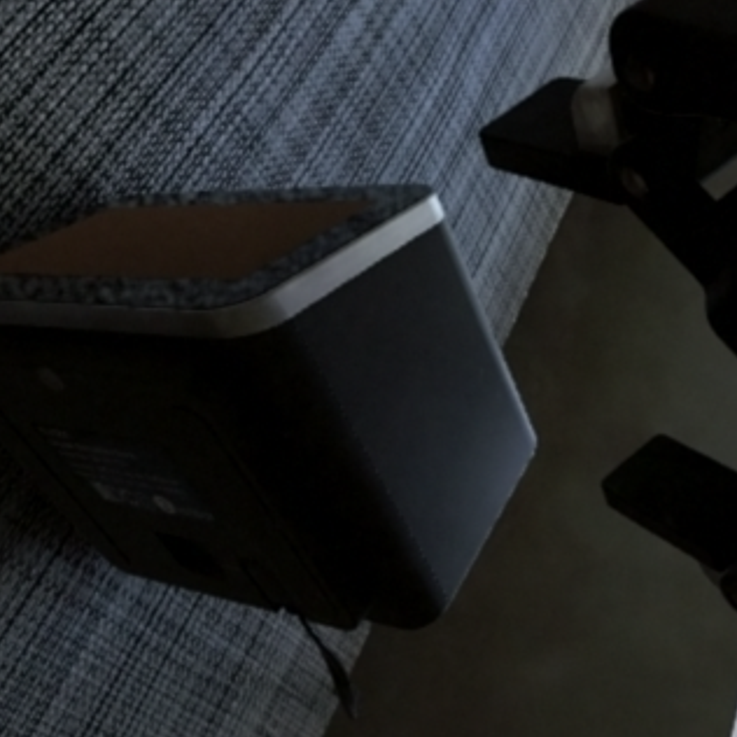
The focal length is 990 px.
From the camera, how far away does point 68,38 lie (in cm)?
24.2

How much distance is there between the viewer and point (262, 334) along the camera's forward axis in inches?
6.23

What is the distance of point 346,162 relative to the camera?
1.044ft

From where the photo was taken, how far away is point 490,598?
1.349 ft

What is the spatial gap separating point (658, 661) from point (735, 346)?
0.837 feet

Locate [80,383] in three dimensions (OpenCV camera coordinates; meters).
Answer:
(-0.049, 0.003, 0.181)

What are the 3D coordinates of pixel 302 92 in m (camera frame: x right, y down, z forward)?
(-0.019, -0.082, 0.302)

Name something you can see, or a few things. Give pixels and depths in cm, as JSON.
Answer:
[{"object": "black alarm clock", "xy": [171, 399], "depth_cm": 16.8}]

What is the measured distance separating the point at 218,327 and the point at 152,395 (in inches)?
0.82

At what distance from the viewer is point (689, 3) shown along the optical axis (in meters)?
0.119

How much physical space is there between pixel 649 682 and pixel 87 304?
268 millimetres

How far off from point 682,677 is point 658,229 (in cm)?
25.7

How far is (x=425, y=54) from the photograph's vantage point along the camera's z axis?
1.135ft

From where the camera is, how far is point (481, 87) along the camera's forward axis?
37.4 cm

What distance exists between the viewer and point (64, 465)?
21.3 cm
